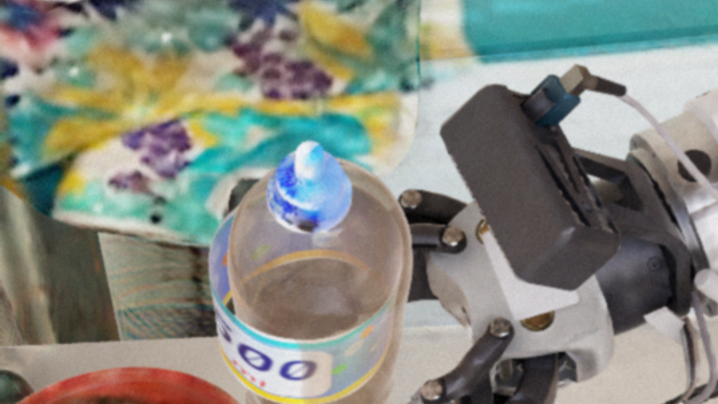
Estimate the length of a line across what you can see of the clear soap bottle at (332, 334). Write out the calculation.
Real size ≈ 6.6 cm
Endpoints: (216, 319), (401, 343)
Apparent size = √((401 − 216)² + (343 − 319)²) = 187 px
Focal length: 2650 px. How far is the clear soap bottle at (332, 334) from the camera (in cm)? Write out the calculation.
Depth = focal length × real size ÷ apparent size = 2650 × 6.6 ÷ 187 = 93.5 cm
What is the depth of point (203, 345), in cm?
132.6
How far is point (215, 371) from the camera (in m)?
1.308
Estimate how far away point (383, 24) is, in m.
1.538
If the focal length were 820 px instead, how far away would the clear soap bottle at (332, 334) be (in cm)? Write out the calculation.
Depth = focal length × real size ÷ apparent size = 820 × 6.6 ÷ 187 = 28.9 cm
